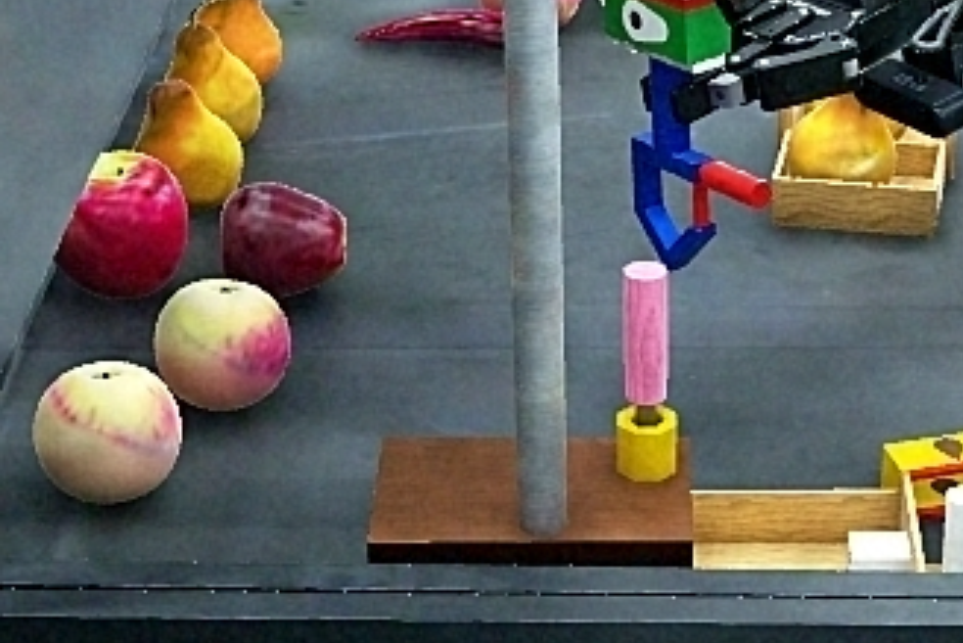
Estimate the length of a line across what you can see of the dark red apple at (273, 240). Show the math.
Physical size ~ 8.1 cm
Opposite edges: (220, 240), (345, 240)
Apparent size = 345 - 220 = 125 px
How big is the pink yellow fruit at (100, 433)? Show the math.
Physical size ~ 8.4 cm
Opposite edges: (35, 450), (179, 414)
Apparent size = sqrt((179 - 35)**2 + (450 - 414)**2) = 148 px
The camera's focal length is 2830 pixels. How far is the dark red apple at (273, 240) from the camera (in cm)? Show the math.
Distance = focal length * physical size / apparent size = 2830 * 8.1 / 125 = 183.4 cm
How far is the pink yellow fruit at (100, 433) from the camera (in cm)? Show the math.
Distance = focal length * physical size / apparent size = 2830 * 8.4 / 148 = 160.6 cm
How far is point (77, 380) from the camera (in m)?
1.63
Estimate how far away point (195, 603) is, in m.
1.45
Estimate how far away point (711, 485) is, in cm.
169.7
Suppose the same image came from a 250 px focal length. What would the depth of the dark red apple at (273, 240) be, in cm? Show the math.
Distance = focal length * physical size / apparent size = 250 * 8.1 / 125 = 16.2 cm
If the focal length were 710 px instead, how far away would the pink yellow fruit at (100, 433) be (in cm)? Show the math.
Distance = focal length * physical size / apparent size = 710 * 8.4 / 148 = 40.3 cm
